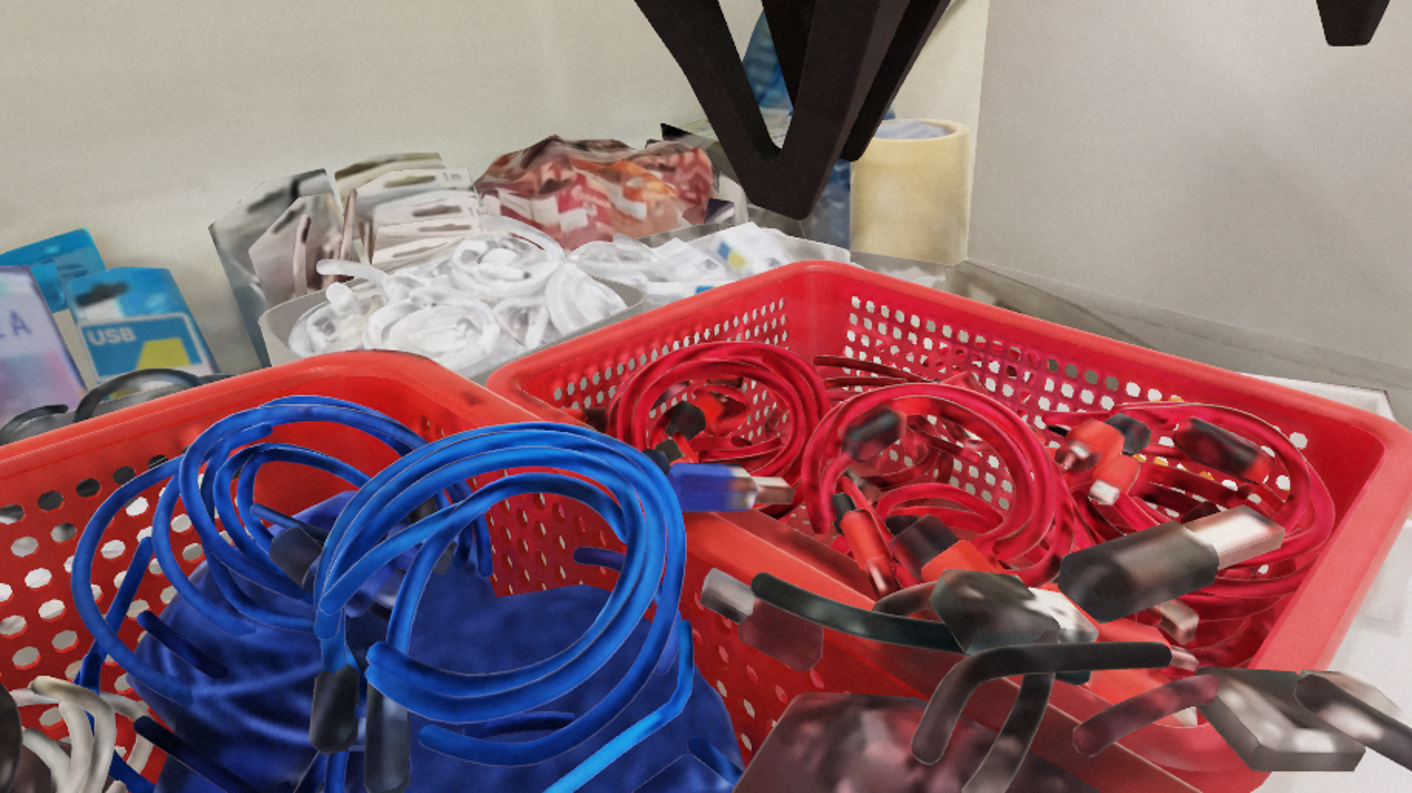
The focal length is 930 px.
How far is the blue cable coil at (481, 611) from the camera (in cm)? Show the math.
True size ≈ 6.3 cm
Edge pixels: (364, 759), (619, 439)
Size in pixels = √((619 - 364)² + (759 - 439)²) = 409 px
Depth = focal length · true size / size in pixels = 930 · 6.3 / 409 = 14.3 cm
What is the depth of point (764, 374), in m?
0.280
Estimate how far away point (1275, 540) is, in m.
0.115
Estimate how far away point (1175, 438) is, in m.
0.255
